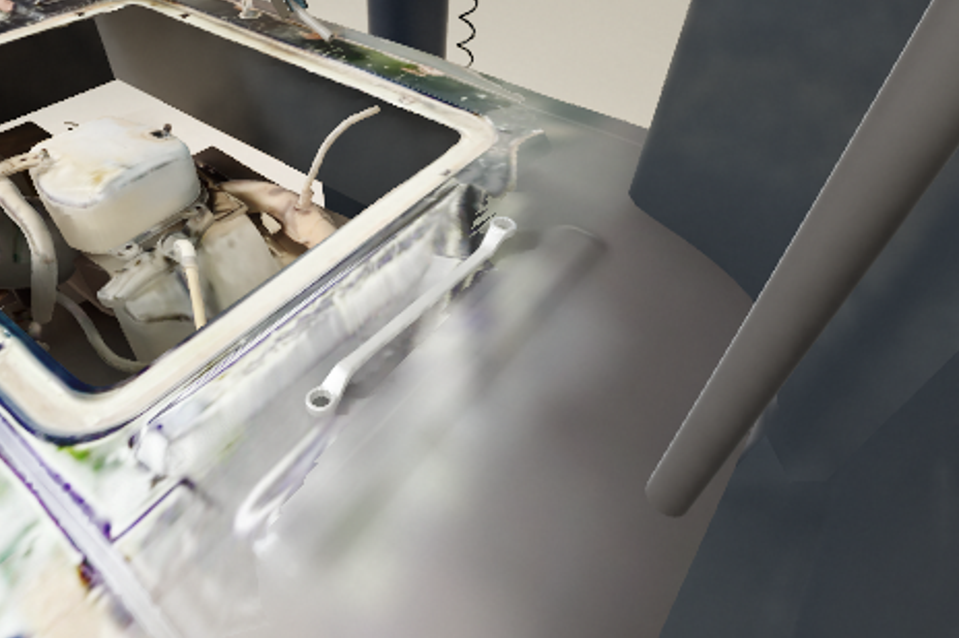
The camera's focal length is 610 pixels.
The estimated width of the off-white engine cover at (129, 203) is 17 centimetres.
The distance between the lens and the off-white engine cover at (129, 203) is 67 centimetres.
